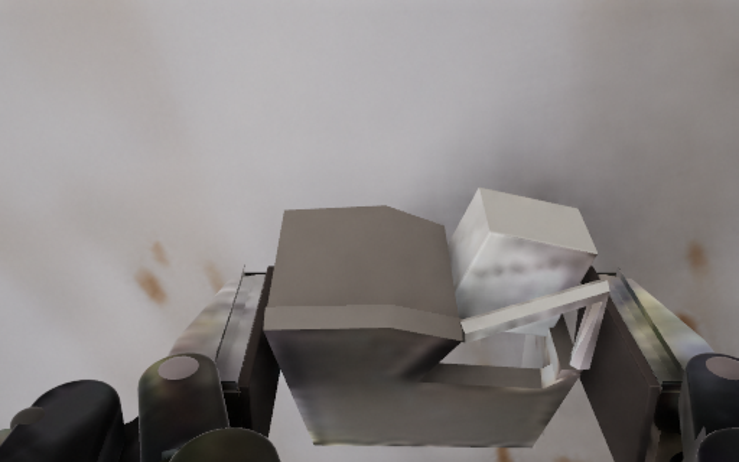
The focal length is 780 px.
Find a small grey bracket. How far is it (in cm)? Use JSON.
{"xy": [358, 329], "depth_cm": 10.9}
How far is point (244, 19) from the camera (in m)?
0.16
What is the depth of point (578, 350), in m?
0.12
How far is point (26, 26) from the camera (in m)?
0.16
